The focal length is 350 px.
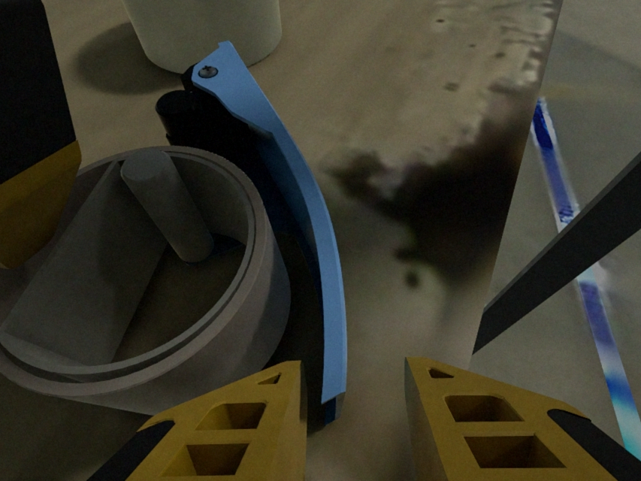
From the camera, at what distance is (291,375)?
0.258ft

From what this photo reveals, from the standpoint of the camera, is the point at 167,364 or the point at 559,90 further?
the point at 559,90

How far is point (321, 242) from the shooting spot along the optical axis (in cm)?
9.7

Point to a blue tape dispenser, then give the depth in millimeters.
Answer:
[95,314], 119 millimeters

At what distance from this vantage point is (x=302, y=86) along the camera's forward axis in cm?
22.9

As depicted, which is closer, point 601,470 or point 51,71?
point 601,470

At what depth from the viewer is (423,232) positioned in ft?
0.539

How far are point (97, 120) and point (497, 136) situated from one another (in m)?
0.239

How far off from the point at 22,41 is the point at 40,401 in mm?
120

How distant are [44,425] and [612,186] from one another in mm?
437

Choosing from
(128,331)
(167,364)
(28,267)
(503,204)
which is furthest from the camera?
(503,204)

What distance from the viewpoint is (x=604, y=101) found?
1.367 meters

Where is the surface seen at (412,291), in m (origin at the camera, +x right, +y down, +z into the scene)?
(0.039, 0.022, 0.148)

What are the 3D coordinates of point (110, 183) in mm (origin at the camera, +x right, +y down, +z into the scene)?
(-70, -19, 118)

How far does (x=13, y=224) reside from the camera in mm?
87

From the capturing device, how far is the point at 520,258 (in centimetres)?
99.3

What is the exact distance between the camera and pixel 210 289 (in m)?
0.151

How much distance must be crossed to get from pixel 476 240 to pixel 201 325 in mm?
128
